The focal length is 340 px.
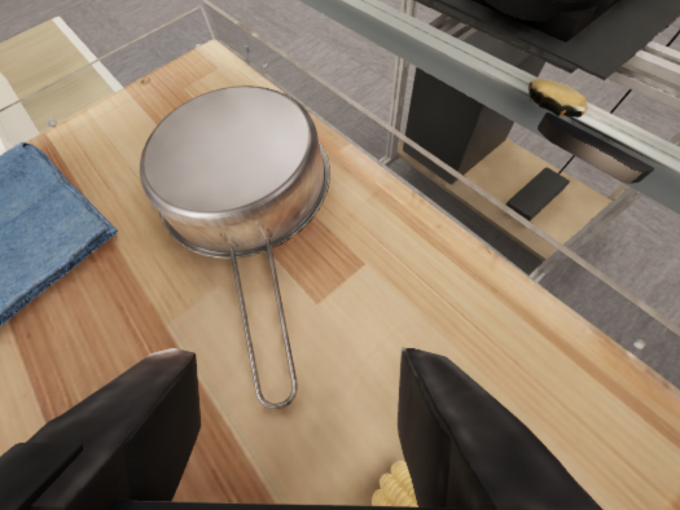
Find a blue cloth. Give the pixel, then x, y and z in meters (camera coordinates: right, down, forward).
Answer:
(7, 251), at (-0.177, -0.002, 0.169)

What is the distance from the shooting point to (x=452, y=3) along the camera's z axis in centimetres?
25.9

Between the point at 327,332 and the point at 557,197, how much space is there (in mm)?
822

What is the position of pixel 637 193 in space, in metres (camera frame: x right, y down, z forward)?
(0.405, -0.084, 0.484)

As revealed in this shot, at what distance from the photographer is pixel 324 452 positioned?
0.13 meters

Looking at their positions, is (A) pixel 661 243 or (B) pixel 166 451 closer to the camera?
(B) pixel 166 451

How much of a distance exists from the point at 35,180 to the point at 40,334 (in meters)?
0.10

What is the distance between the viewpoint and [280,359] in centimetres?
14.5

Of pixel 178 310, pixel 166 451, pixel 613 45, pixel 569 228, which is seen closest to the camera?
pixel 166 451

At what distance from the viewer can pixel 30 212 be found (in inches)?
7.08

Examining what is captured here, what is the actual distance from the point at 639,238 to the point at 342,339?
0.98m

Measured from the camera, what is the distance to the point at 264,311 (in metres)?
0.15

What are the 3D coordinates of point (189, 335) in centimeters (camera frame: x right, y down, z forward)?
(-7.0, 3.8, 15.1)

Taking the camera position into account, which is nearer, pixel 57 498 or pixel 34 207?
pixel 57 498

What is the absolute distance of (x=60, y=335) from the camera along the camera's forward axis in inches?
6.05

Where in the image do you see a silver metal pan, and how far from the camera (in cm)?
(241, 187), 15.2 cm

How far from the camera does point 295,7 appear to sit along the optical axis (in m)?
1.37

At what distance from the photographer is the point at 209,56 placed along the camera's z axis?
249mm

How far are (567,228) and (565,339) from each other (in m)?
0.73
